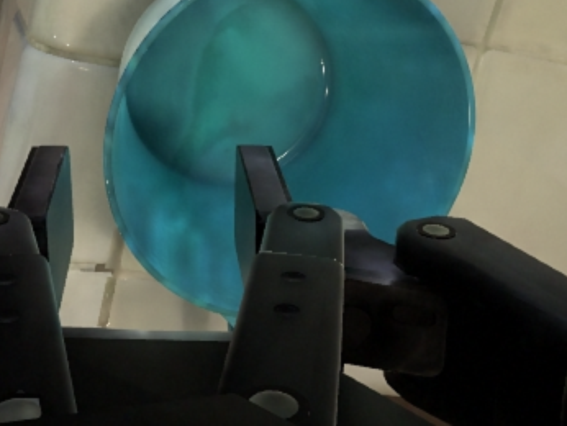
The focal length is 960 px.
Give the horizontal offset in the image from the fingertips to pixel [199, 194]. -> Roughly 1.2 centimetres right for pixel [199, 194].
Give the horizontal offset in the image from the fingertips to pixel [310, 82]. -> Roughly 4.7 centimetres right for pixel [310, 82].
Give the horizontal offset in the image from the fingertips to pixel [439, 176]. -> Roughly 7.6 centimetres right for pixel [439, 176].
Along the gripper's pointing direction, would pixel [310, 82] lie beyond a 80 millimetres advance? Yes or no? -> Yes.
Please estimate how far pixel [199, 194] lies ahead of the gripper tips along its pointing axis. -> 9.2 centimetres or so.
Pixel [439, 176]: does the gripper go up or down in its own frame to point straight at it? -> Move down.
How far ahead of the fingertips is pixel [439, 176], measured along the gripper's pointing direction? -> 6.1 centimetres along the approach axis.
